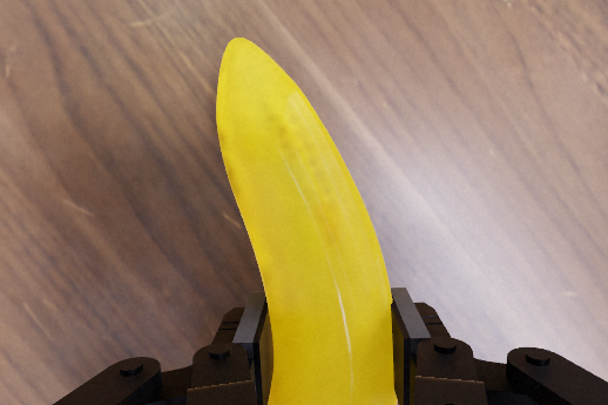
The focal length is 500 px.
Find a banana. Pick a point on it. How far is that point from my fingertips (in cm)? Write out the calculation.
Where the fingertips would meet: at (329, 327), depth ≈ 15.2 cm
Banana: at (343, 349), depth ≈ 12.8 cm
Ahead = object depth - fingertip depth = 12.8 - 15.2 = -2.4 cm
Right of the fingertips ≈ 0.3 cm
Down from the fingertips ≈ 0.1 cm
Distance = √(ahead² + right² + down²) = √((-2.4)² + 0.3² + 0.1²) = 2.4 cm
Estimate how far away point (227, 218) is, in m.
0.194
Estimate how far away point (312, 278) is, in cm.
12.9
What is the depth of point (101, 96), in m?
0.194
